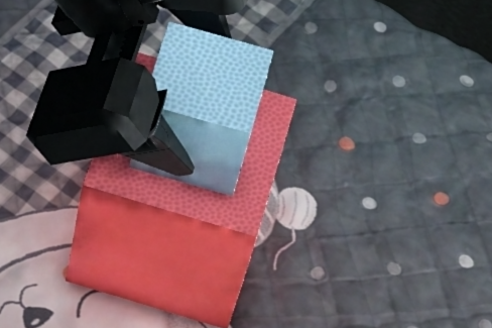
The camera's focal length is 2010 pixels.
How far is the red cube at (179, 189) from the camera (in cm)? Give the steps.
Real size ~ 9.9 cm
Endpoints: (90, 163), (263, 214)
Size in pixels = sqrt((263 - 90)**2 + (214 - 163)**2) = 180 px
Depth = focal length * real size / size in pixels = 2010 * 9.9 / 180 = 110.5 cm
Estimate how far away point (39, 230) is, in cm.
119.2
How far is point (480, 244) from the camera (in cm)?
124.0
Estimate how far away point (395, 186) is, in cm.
125.6
